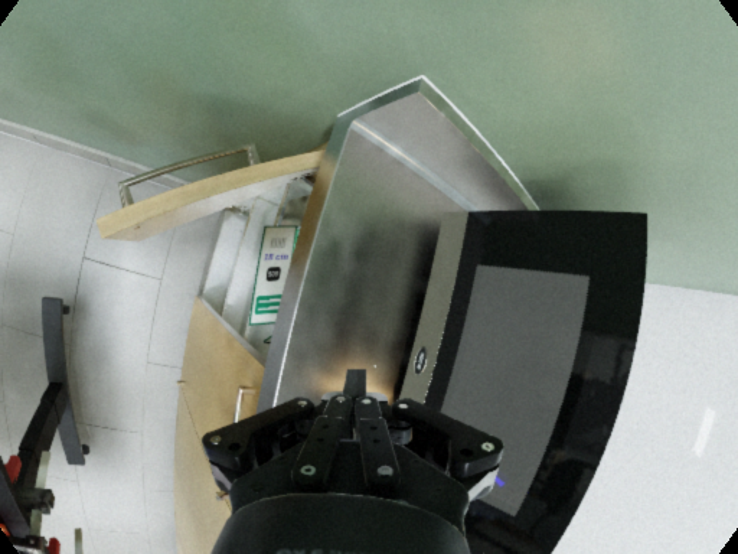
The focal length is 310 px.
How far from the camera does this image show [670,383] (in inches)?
17.97

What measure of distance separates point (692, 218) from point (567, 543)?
0.86 meters

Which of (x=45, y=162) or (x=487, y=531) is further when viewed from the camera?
(x=45, y=162)

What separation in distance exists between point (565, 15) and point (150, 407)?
1376mm

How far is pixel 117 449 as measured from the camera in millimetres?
766

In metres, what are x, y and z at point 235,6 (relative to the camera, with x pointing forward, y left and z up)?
(0.174, 0.115, 0.233)

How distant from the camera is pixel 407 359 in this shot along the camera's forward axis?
411mm

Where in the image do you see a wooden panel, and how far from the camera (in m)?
(144,215), 0.227 m

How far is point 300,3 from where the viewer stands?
172mm

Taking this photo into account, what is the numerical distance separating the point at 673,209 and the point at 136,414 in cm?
152.2

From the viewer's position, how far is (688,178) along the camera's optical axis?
19.5 centimetres

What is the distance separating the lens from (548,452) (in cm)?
22.5

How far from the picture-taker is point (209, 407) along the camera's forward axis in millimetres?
543

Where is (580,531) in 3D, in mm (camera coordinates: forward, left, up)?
(482, -570, -687)

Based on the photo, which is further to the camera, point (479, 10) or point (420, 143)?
point (420, 143)

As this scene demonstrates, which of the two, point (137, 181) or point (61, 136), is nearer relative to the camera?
point (137, 181)

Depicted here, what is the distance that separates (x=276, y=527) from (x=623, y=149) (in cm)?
38.0

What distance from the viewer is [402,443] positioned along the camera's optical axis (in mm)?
136
